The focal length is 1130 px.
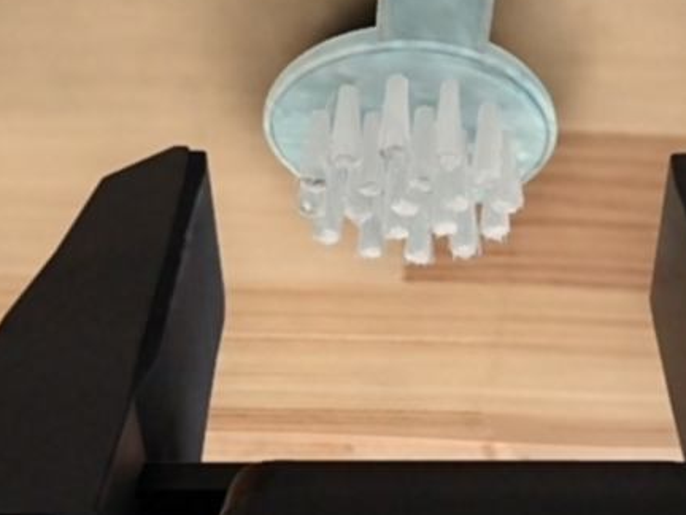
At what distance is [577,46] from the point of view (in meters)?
0.163

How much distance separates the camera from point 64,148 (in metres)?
0.179

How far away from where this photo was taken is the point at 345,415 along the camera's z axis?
0.214m

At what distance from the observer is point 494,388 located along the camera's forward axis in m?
0.208

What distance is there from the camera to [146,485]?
104 mm

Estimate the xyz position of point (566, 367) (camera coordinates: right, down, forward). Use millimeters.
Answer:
(40, 20, 203)

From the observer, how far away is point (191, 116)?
0.174 meters

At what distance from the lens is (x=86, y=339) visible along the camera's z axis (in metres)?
0.106

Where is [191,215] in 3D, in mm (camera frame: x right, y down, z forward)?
(-16, -5, 121)

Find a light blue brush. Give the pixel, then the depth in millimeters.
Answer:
[431, 145], 149 millimeters

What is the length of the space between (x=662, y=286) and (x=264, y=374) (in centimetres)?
9.4

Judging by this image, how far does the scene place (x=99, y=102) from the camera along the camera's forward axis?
0.173 m
